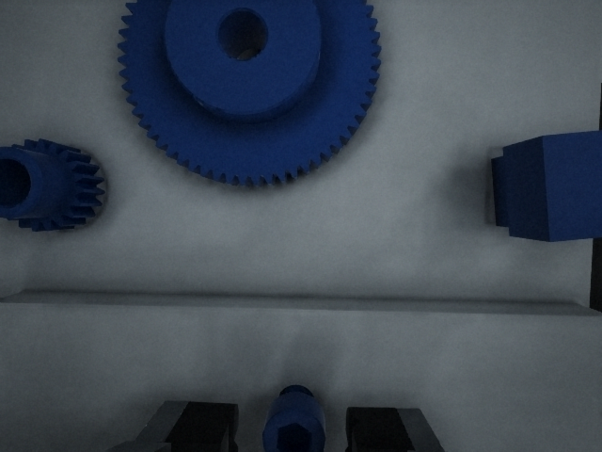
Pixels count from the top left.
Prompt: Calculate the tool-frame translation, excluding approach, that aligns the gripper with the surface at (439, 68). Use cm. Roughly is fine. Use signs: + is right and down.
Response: (4, -8)

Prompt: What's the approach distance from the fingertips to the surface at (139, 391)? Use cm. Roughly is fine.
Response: 1

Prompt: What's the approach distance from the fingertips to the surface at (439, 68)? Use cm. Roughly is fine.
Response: 2

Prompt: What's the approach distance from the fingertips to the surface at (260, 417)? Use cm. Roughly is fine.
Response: 1

